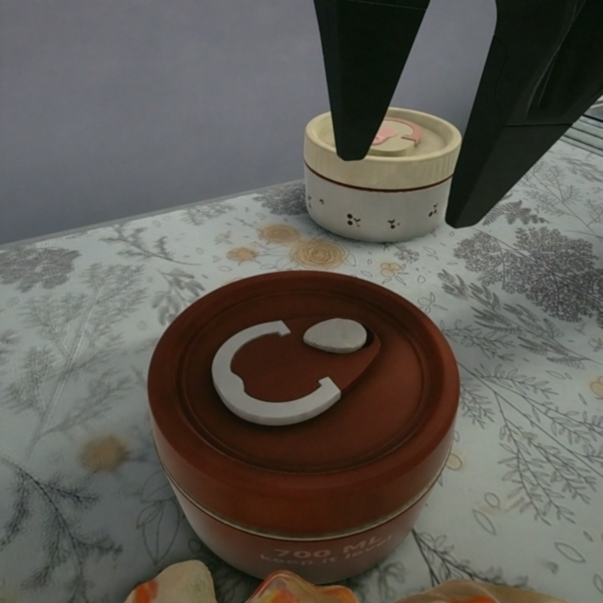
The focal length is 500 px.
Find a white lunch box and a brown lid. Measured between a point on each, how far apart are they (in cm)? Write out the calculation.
White lunch box: pixel (373, 215), depth: about 35.7 cm
Brown lid: pixel (267, 386), depth: about 17.5 cm
Offset in the image plane: about 11.1 cm
Depth offset = 35.7 - 17.5 = 18.2 cm
Distance = sqrt(offset in the image plane^2 + depth offset^2) = sqrt(11.1^2 + 18.2^2) = 21.3 cm
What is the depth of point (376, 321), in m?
0.212
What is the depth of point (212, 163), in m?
0.487
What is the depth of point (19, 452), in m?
0.227
